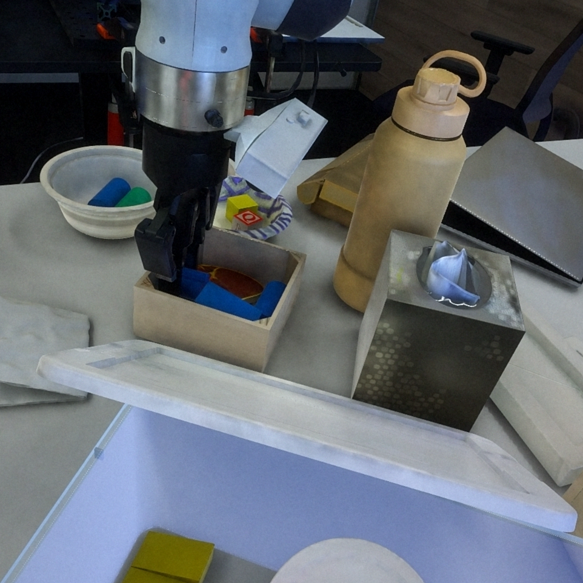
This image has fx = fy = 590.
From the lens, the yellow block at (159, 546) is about 40 centimeters away.
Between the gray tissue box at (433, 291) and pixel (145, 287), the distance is 25 centimeters.
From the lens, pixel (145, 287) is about 53 centimeters away.
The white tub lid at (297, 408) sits 45 centimeters from the camera.
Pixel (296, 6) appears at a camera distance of 47 centimeters.
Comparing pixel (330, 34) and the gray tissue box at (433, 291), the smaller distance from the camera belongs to the gray tissue box at (433, 291).
